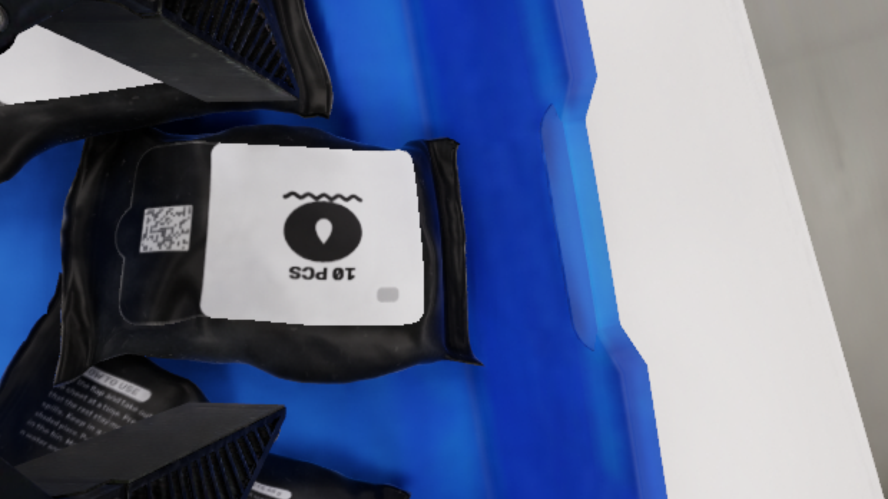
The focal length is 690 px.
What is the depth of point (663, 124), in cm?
32.7
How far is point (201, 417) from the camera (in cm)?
15.9
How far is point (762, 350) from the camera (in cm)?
34.3
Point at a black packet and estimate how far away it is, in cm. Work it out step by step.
Pixel: (152, 212)
Endpoints: (266, 124), (269, 374)
Span in pixels = √((269 − 266)² + (374 − 124)²) = 250 px
Physical span ≈ 7.6 cm
Depth = focal length × physical span / span in pixels = 690 × 7.6 / 250 = 21.0 cm
